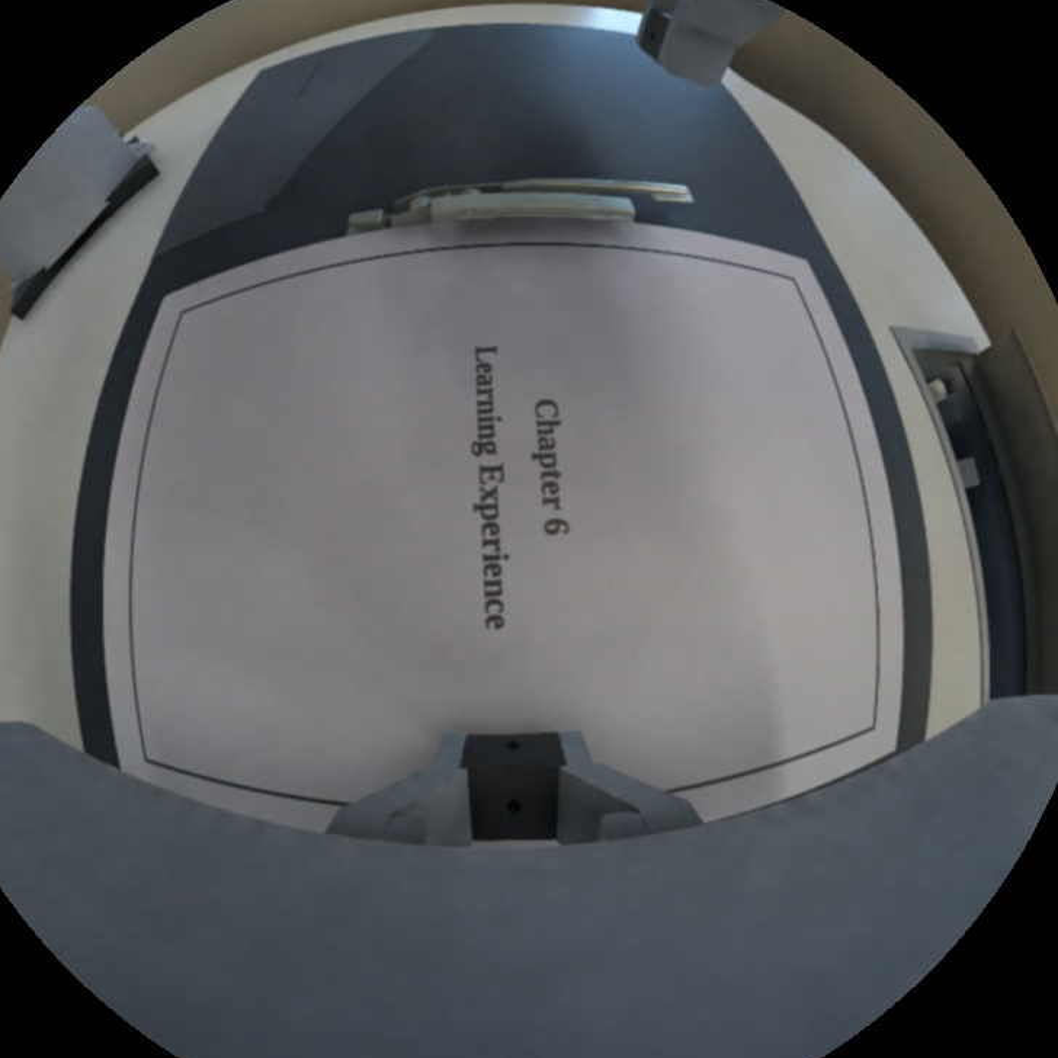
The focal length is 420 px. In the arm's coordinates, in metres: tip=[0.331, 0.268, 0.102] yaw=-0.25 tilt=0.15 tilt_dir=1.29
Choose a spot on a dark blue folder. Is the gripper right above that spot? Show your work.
Dark blue folder: at (318, 130)
Going straight down, the gripper lands at: (511, 737)
Error right in the image ≈ -0.098 m
Error up in the image ≈ 0.284 m
Image right, in the arm's axes = (cos(yaw), sin(yaw)) = (cos(-0.25), sin(-0.25)) = (0.969, -0.247)
Image up, in the arm's axes = (-sin(yaw), cos(yaw)) = (0.247, 0.969)
Move = error right × image right + error up × image up = -0.098 × (0.969, -0.247) + 0.284 × (0.247, 0.969) = (-0.025, 0.299) m
Target = tip + move = (0.331, 0.268) + (-0.025, 0.299) = (0.306, 0.567) m
Distance to move = √((-0.025)² + 0.299²) = 0.300 m
Lined up (within 0.02 m)? 0.300 ≥ 0.02, so no
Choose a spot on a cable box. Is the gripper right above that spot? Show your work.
Cable box: at (952, 419)
Going straight down, the gripper lands at: (511, 737)
Error right in the image ≈ 0.331 m
Error up in the image ≈ 0.142 m
Image right, in the arm's axes = (cos(yaw), sin(yaw)) = (cos(-0.25), sin(-0.25)) = (0.969, -0.247)
Image up, in the arm's axes = (-sin(yaw), cos(yaw)) = (0.247, 0.969)
Move = error right × image right + error up × image up = 0.331 × (0.969, -0.247) + 0.142 × (0.247, 0.969) = (0.356, 0.056) m
Target = tip + move = (0.331, 0.268) + (0.356, 0.056) = (0.687, 0.324) m
Distance to move = √(0.356² + 0.056²) = 0.360 m
Lined up (within 0.02 m)? 0.360 ≥ 0.02, so no
